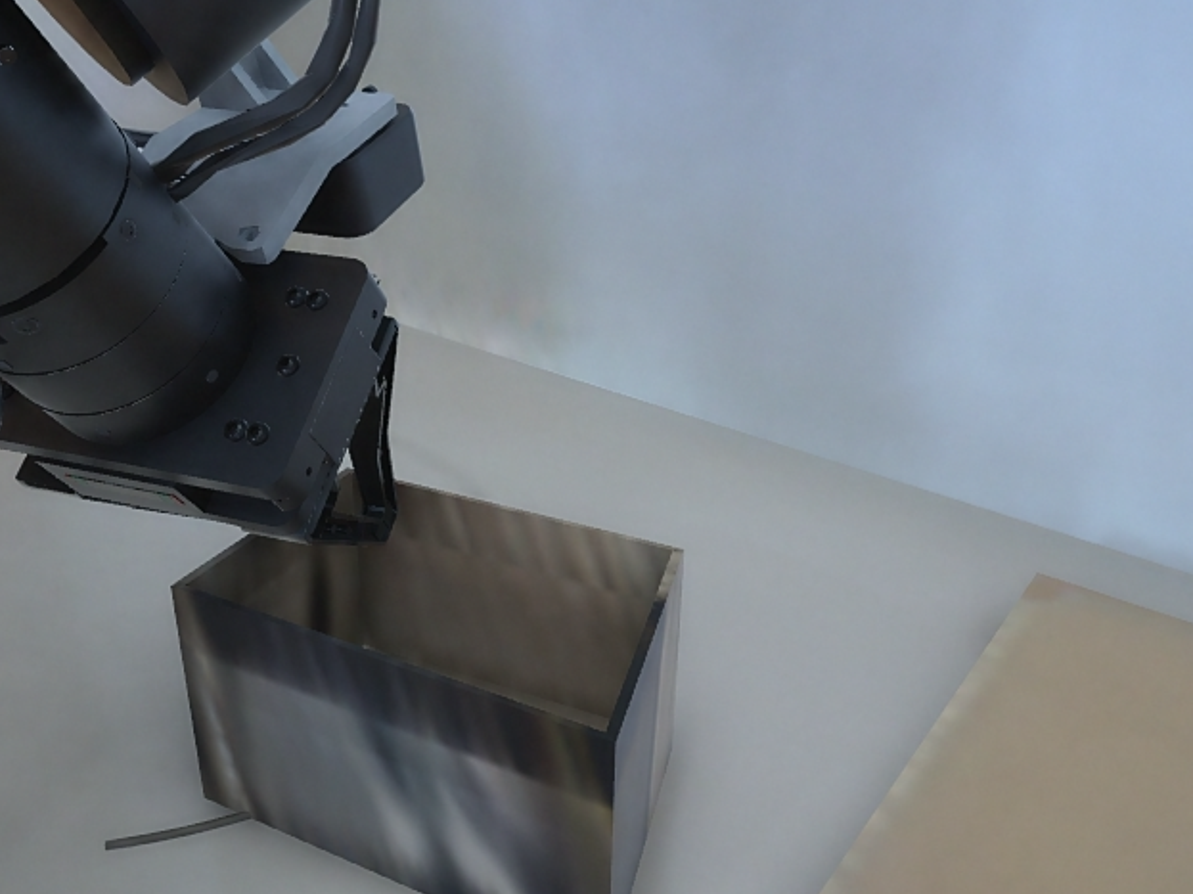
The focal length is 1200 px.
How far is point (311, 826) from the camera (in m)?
0.345
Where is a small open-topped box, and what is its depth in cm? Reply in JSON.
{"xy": [473, 739], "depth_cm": 29.9}
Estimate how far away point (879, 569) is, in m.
0.507
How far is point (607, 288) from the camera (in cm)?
65.5
